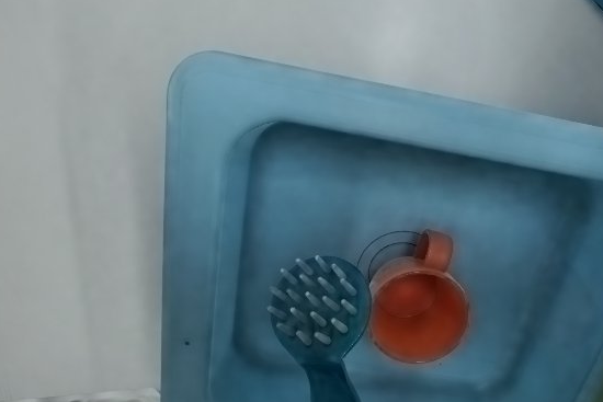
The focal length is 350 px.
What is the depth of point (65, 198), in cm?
25.3
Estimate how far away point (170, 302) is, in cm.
16.9
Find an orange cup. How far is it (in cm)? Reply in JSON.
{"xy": [434, 317], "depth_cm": 22.7}
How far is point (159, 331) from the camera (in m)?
0.291
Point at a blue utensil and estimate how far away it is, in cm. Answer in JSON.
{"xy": [313, 299], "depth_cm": 12.3}
